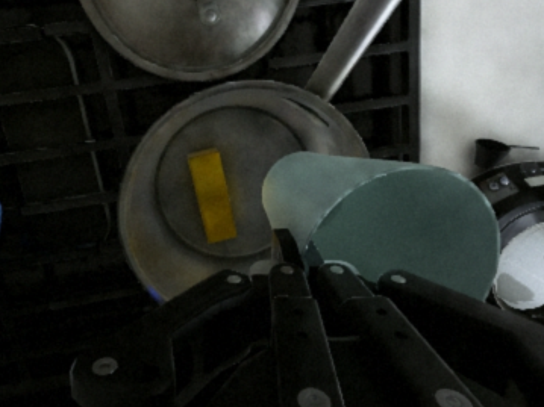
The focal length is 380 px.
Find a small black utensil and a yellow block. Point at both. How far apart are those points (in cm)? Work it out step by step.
Small black utensil: pixel (491, 155), depth ≈ 40.8 cm
Yellow block: pixel (202, 162), depth ≈ 32.9 cm
Gap in the image plane ≈ 30.8 cm
Depth gap = 40.8 - 32.9 = 7.9 cm
Distance = √(gap in the image plane² + depth gap²) = √(30.8² + 7.9²) = 31.8 cm
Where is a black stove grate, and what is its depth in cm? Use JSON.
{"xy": [409, 64], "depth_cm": 36.4}
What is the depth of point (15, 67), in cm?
34.9
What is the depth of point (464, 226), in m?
0.169
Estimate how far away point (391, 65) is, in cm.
40.0
